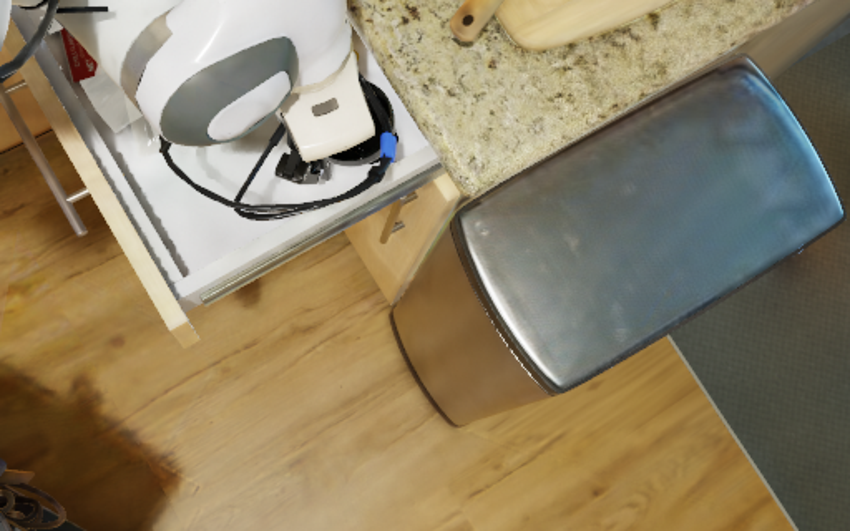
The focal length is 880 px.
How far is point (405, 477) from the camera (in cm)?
159.0
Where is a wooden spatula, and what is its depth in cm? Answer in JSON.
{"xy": [465, 32], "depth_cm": 79.2}
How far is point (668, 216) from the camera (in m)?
1.075
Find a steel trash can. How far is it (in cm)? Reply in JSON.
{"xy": [613, 223], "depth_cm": 106.2}
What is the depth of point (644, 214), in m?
1.071
